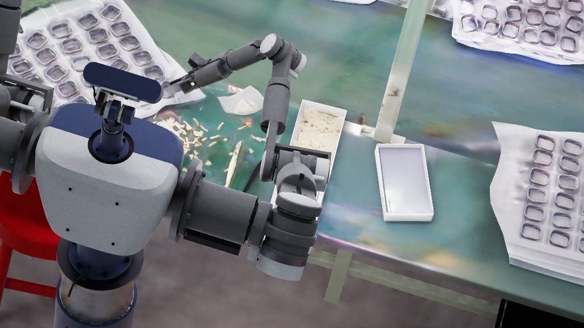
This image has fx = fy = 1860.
Planning a pinch grasp: is the shallow open box @ x=402, y=187 narrower than the 0.06 m finger gap? Return JSON. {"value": false}
